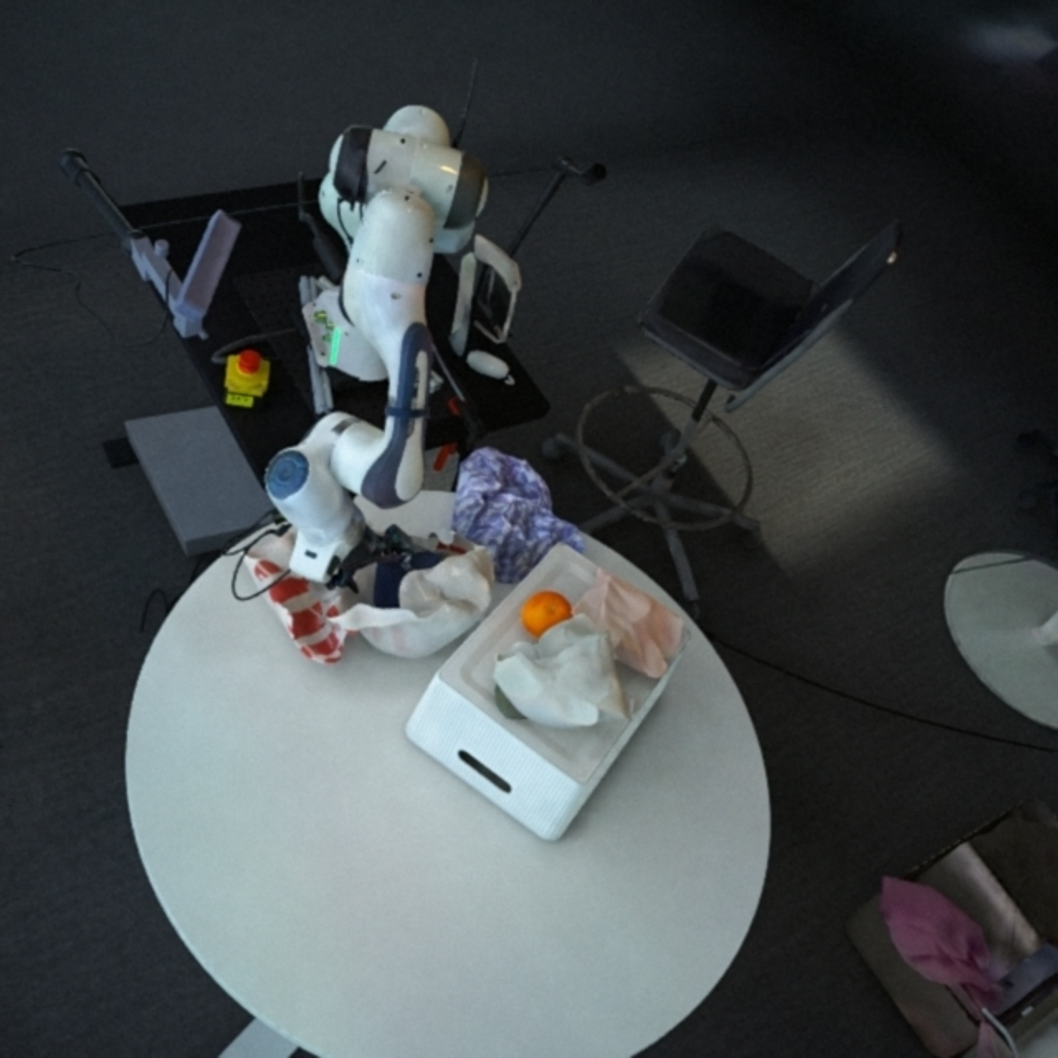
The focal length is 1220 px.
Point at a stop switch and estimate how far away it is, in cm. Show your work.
Location: (248, 371)
Opposite edges: (242, 408), (251, 350)
Size in the image = √((251 - 242)² + (408 - 350)²) = 59 px
Real size ≈ 10.5 cm
Distance from the camera = focal length · real size / size in the image = 1220 · 10.5 / 59 = 217.1 cm
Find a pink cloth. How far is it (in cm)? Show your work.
Location: (629, 610)
Opposite edges: (585, 594), (674, 655)
Size in the image = √((674 - 585)² + (655 - 594)²) = 108 px
Real size ≈ 16.7 cm
Distance from the camera = focal length · real size / size in the image = 1220 · 16.7 / 108 = 188.6 cm
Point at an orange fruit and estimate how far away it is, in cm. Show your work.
Location: (536, 615)
Opposite edges: (524, 625), (565, 598)
Size in the image = √((565 - 524)² + (625 - 598)²) = 49 px
Real size ≈ 7.4 cm
Distance from the camera = focal length · real size / size in the image = 1220 · 7.4 / 49 = 184.2 cm
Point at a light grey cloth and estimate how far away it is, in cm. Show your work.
Location: (582, 663)
Opposite edges: (516, 706), (614, 662)
Size in the image = √((614 - 516)² + (706 - 662)²) = 107 px
Real size ≈ 15.5 cm
Distance from the camera = focal length · real size / size in the image = 1220 · 15.5 / 107 = 176.7 cm
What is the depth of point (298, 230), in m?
2.515
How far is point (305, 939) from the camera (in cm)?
163.5
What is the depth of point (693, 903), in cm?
182.6
